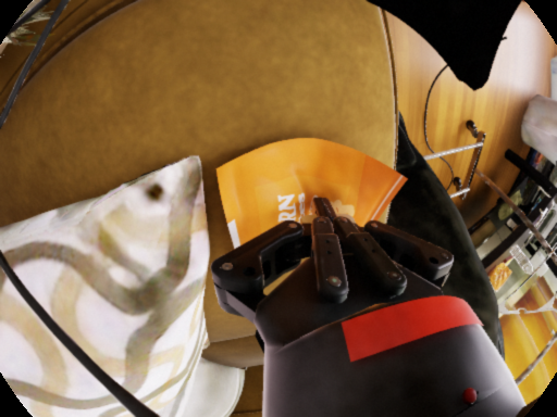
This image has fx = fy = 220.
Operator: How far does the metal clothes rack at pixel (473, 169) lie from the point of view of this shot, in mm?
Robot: 735 millimeters
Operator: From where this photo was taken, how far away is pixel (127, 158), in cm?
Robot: 13.4 centimeters
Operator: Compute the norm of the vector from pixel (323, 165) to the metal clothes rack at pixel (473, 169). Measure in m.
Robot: 1.054 meters
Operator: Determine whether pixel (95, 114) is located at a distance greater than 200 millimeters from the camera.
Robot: no
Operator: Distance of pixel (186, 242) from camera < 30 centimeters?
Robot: yes
